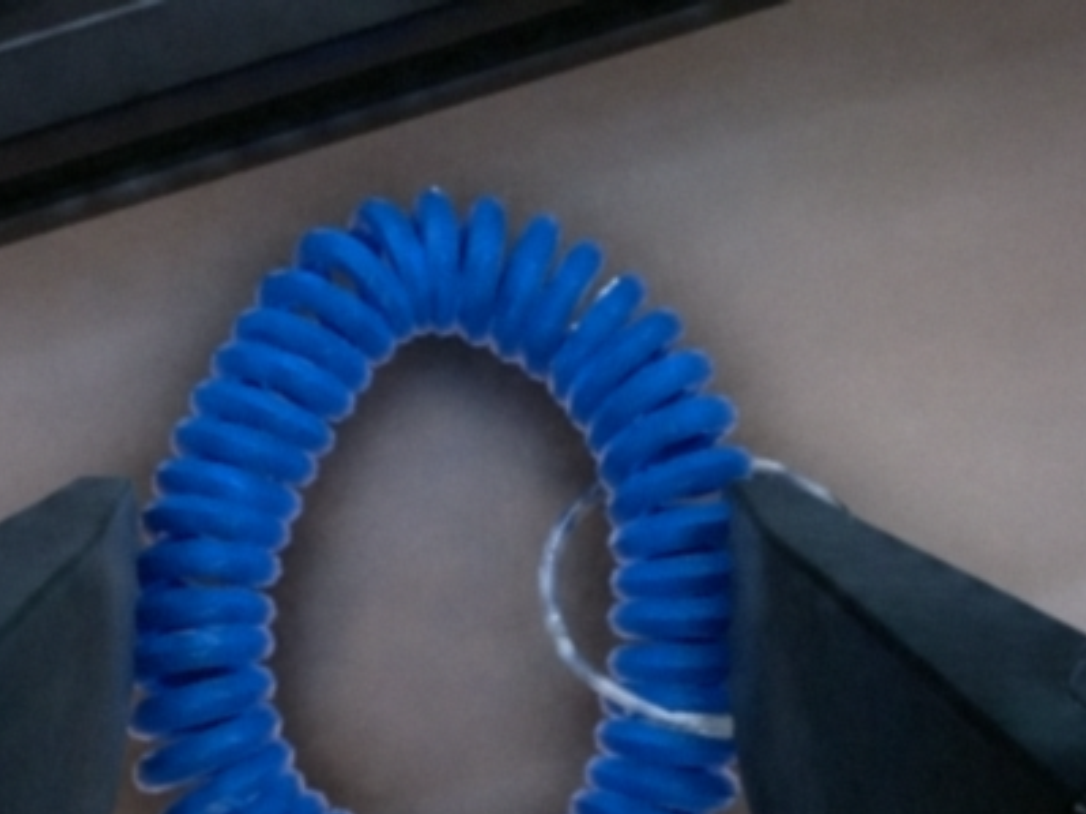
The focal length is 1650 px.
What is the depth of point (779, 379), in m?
0.131
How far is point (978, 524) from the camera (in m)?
0.129
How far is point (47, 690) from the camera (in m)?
0.091
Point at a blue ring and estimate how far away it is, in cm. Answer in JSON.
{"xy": [668, 717], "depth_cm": 11.1}
